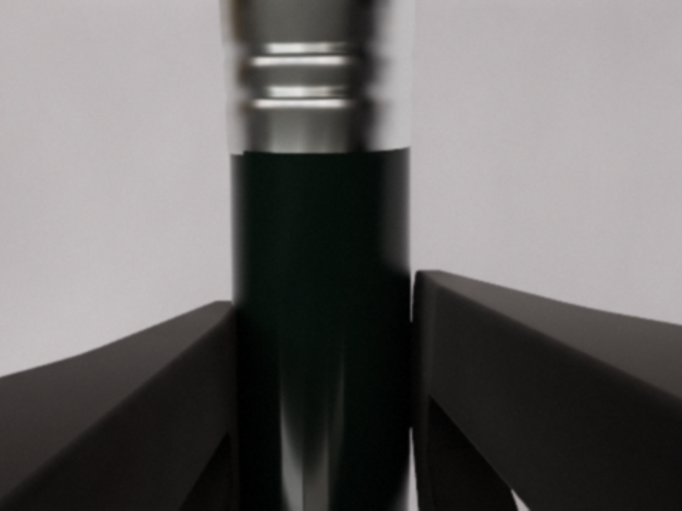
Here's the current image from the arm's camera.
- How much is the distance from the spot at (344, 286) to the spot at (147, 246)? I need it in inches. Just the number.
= 4.7
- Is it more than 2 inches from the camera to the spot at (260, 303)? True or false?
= true
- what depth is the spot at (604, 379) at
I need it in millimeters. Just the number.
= 37
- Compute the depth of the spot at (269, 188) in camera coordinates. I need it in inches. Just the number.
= 3.0
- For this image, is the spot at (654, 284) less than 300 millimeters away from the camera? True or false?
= true
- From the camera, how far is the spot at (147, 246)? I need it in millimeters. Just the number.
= 190
